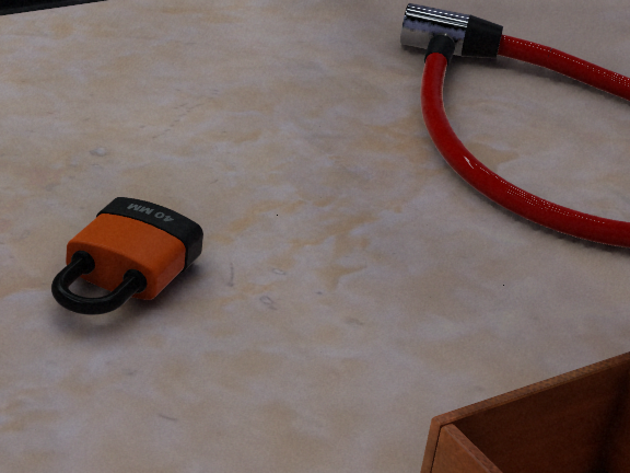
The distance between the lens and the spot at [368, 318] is 65.2 cm.
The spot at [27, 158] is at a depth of 73.2 cm.
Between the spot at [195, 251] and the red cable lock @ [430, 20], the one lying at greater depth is the red cable lock @ [430, 20].
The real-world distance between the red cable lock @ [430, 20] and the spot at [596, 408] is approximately 38.0 cm.
